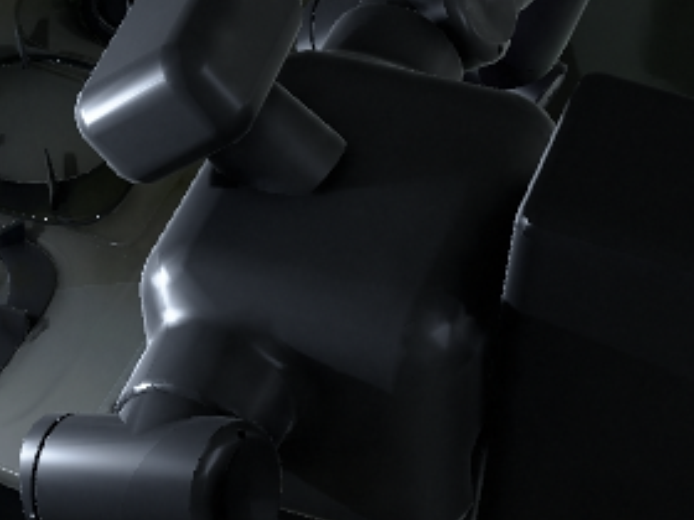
**Compute the depth of the point at (667,268) in camera coordinates.**
Around 1.38m.

**Find the depth of the point at (439,3).**
Around 1.66m.

**Is the separation between the point at (152,313) and the camera under 0.78m? Return a boolean.**
False

**Please determine how far apart the point at (571,362) and the point at (667,268) are.**
Around 0.11m.

**Measure the straight-line distance from the point at (112,80) to the point at (422,87).**
Around 0.22m.

**The point at (571,362) is how far from the camera?**
Around 1.46m.

**Estimate the distance from the camera to the point at (112,80).**
Around 1.46m.

**For this image, determine the depth of the point at (261,454).**
Around 1.41m.

